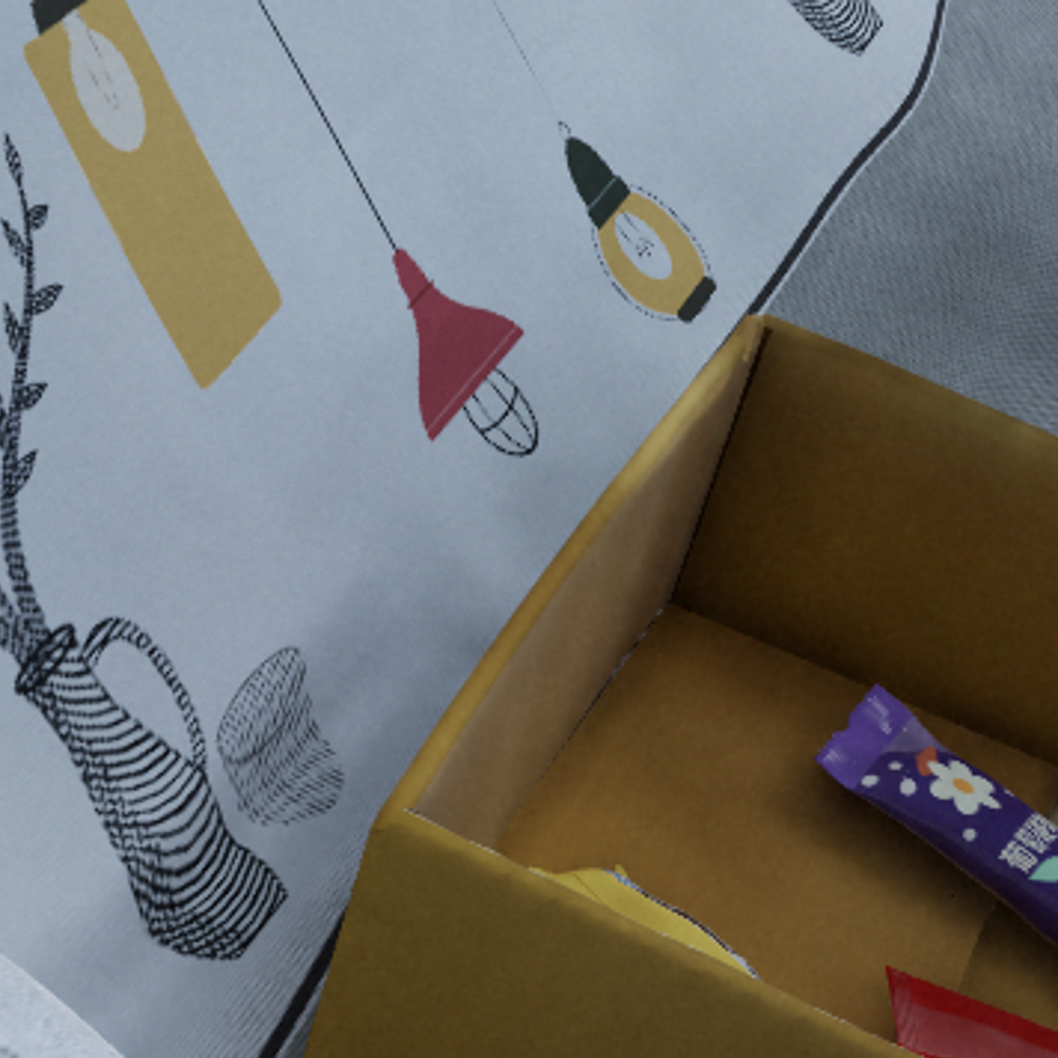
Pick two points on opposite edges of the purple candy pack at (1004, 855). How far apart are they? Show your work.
True size ≈ 2.5 cm
Opposite edges: (982, 885), (1037, 814)
Apparent size = √((1037 − 982)² + (885 − 814)²) = 90 px
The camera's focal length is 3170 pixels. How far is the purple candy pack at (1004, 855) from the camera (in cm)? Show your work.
Depth = focal length × true size / apparent size = 3170 × 2.5 / 90 = 88.1 cm
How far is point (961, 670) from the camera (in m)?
0.91
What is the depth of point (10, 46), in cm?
83.1
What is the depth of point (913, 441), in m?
0.88
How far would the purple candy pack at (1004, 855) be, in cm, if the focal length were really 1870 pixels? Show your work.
Depth = focal length × true size / apparent size = 1870 × 2.5 / 90 = 51.9 cm
